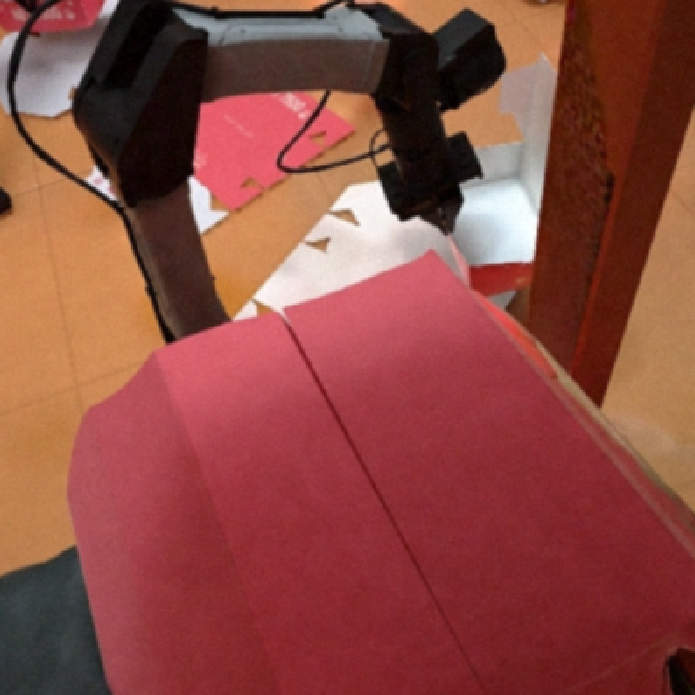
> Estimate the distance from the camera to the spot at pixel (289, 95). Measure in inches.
48.8 in.
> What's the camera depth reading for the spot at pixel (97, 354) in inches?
38.9 in.
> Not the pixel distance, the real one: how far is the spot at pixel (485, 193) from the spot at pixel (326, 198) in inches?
9.1 in.
